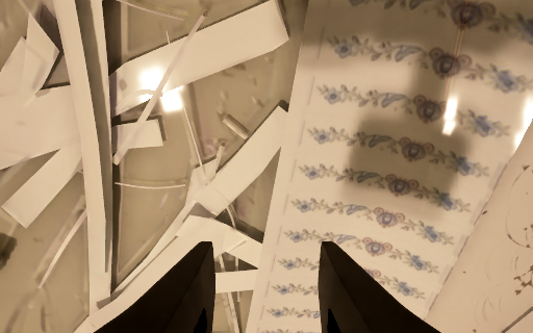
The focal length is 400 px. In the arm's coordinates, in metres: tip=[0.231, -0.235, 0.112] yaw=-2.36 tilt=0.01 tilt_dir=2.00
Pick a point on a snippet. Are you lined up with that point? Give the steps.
Snippet: at (227, 284)
Going straight down, the gripper lands at: (267, 105)
Offset right in the image ≈ -0.023 m
Offset up in the image ≈ -0.108 m
Image right, in the arm's axes = (cos(yaw), sin(yaw)) = (cos(-2.36), sin(-2.36)) = (-0.710, -0.704)
Image up, in the arm's axes = (-sin(yaw), cos(yaw)) = (0.704, -0.710)
Move = offset right * image right + offset up * image up = -0.023 * (-0.710, -0.704) + (-0.108) * (0.704, -0.710) = (-0.060, 0.093) m
Goal = tip + move = (0.231, -0.235) + (-0.060, 0.093) = (0.171, -0.142) m
Distance to move = sqrt((-0.060)^2 + 0.093^2) = 0.111 m
Lined up (within 0.02 m)? 0.111 >= 0.02, so no
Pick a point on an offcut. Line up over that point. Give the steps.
Offcut: at (68, 39)
Going straight down, the gripper lands at: (267, 105)
Offset right in the image ≈ -0.076 m
Offset up in the image ≈ 0.034 m
Image right, in the arm's axes = (cos(yaw), sin(yaw)) = (cos(-2.36), sin(-2.36)) = (-0.710, -0.704)
Image up, in the arm's axes = (-sin(yaw), cos(yaw)) = (0.704, -0.710)
Move = offset right * image right + offset up * image up = -0.076 * (-0.710, -0.704) + 0.034 * (0.704, -0.710) = (0.078, 0.029) m
Goal = tip + move = (0.231, -0.235) + (0.078, 0.029) = (0.309, -0.206) m
Distance to move = sqrt(0.078^2 + 0.029^2) = 0.083 m
Lined up before moving (within 0.02 m)? 0.083 >= 0.02, so no
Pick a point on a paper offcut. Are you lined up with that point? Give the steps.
Paper offcut: at (36, 184)
Going straight down, the gripper lands at: (267, 105)
Offset right in the image ≈ -0.119 m
Offset up in the image ≈ -0.043 m
Image right, in the arm's axes = (cos(yaw), sin(yaw)) = (cos(-2.36), sin(-2.36)) = (-0.710, -0.704)
Image up, in the arm's axes = (-sin(yaw), cos(yaw)) = (0.704, -0.710)
Move = offset right * image right + offset up * image up = -0.119 * (-0.710, -0.704) + (-0.043) * (0.704, -0.710) = (0.054, 0.114) m
Goal = tip + move = (0.231, -0.235) + (0.054, 0.114) = (0.285, -0.121) m
Distance to move = sqrt(0.054^2 + 0.114^2) = 0.126 m
Lined up (within 0.02 m)? 0.126 >= 0.02, so no
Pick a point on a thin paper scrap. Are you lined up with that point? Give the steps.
Thin paper scrap: at (61, 248)
Going straight down, the gripper lands at: (267, 105)
Offset right in the image ≈ -0.116 m
Offset up in the image ≈ -0.084 m
Image right, in the arm's axes = (cos(yaw), sin(yaw)) = (cos(-2.36), sin(-2.36)) = (-0.710, -0.704)
Image up, in the arm's axes = (-sin(yaw), cos(yaw)) = (0.704, -0.710)
Move = offset right * image right + offset up * image up = -0.116 * (-0.710, -0.704) + (-0.084) * (0.704, -0.710) = (0.023, 0.141) m
Goal = tip + move = (0.231, -0.235) + (0.023, 0.141) = (0.254, -0.094) m
Distance to move = sqrt(0.023^2 + 0.141^2) = 0.143 m
Lined up (within 0.02 m)? 0.143 >= 0.02, so no
